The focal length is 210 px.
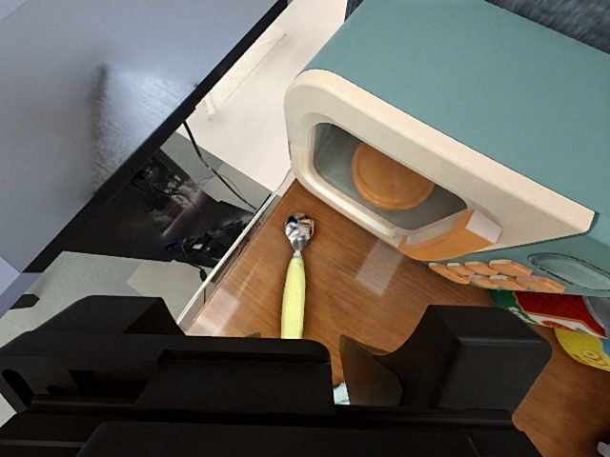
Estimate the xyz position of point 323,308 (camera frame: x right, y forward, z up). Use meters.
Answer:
(0.020, 0.228, -0.088)

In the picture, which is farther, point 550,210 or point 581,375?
point 581,375

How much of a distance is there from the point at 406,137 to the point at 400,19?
75 millimetres

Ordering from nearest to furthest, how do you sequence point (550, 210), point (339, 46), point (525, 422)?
point (550, 210), point (339, 46), point (525, 422)

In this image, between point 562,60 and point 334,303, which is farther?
point 334,303

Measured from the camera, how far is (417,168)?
0.116 meters

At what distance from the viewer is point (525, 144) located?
0.101 meters

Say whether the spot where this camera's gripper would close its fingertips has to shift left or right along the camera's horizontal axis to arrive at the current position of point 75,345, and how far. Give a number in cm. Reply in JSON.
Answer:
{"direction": "left", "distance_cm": 3.7}

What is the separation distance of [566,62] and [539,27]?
26 millimetres

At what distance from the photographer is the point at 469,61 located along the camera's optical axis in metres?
0.112

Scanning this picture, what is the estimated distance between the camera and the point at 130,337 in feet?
0.126

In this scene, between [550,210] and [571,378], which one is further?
[571,378]

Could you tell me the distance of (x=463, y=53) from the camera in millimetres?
113

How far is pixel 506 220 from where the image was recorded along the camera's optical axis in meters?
0.111

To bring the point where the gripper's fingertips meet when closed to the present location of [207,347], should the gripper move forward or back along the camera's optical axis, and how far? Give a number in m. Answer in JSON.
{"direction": "back", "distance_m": 0.111}

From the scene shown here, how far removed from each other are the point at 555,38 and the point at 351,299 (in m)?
0.233

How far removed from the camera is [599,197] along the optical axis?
0.095 m

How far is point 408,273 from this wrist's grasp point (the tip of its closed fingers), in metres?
0.151

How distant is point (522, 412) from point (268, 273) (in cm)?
28.9

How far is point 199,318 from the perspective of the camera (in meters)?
0.226

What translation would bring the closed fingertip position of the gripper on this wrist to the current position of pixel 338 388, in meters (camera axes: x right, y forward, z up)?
(0.036, 0.057, -0.079)

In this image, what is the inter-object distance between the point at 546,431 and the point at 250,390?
13.52 inches

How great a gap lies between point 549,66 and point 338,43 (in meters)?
0.112

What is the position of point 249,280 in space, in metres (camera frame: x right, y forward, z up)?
(-0.062, 0.234, -0.058)

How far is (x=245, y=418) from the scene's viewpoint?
0.030 m

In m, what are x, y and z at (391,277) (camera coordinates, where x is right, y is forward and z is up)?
(0.097, 0.235, -0.055)

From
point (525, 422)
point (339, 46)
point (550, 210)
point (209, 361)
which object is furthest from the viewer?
point (525, 422)
